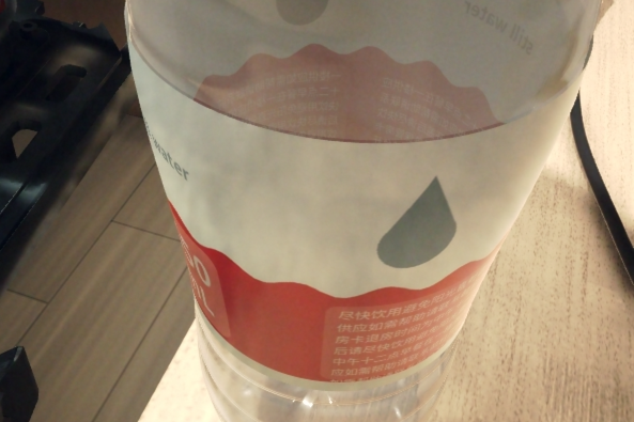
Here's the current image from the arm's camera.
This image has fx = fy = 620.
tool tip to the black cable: 180 millimeters
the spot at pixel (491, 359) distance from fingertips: 113 millimeters
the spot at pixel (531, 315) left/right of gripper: right
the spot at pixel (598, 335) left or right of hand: right
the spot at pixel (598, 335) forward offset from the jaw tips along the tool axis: 76 millimeters
